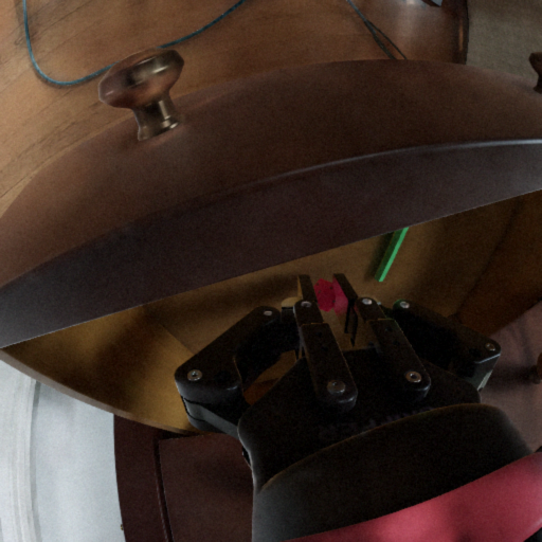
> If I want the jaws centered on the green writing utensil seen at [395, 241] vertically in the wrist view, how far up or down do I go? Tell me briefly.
Estimate: 30 mm up.
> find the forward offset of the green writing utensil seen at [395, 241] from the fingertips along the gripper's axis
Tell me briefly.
5 mm forward.
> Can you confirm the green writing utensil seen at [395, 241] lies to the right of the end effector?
yes
